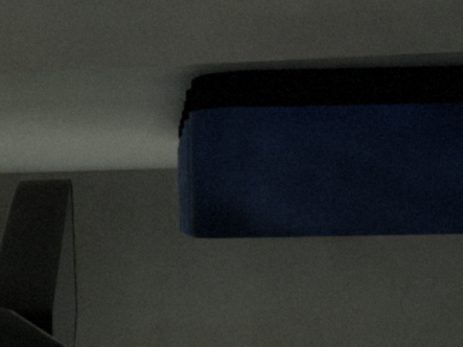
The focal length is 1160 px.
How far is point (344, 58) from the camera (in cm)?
14.4
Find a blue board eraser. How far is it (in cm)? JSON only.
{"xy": [274, 141], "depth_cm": 15.3}
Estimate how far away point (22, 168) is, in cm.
43.2
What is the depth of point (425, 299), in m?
0.426
